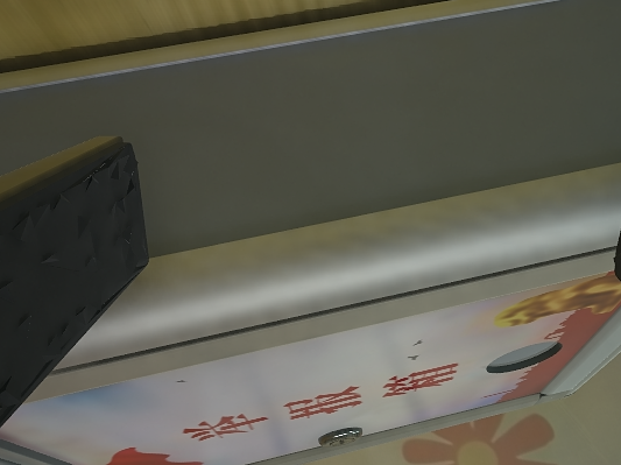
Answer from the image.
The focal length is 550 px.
**At what distance from the camera does the spot at (241,159) appear? A rough figure will do.**
14 centimetres

**Could you tell me how far to the left or right the spot at (554,395) is from the fingers? A rough figure will do.**
10 centimetres right

**How far does the hand need to go straight ahead to be even with the spot at (554,395)? A rough figure will do.**
15 centimetres

